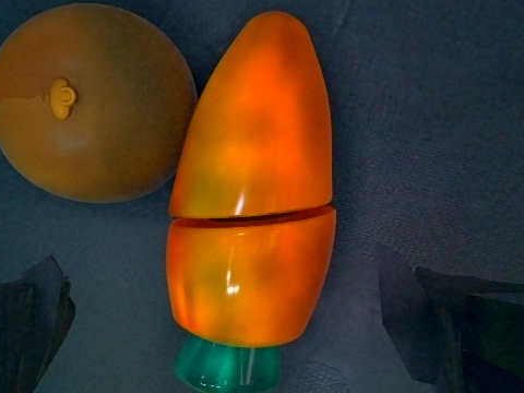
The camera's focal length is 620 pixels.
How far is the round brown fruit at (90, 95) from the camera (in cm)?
13.2
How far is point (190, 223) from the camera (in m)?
0.15
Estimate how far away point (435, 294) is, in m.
0.10
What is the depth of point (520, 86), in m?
0.15
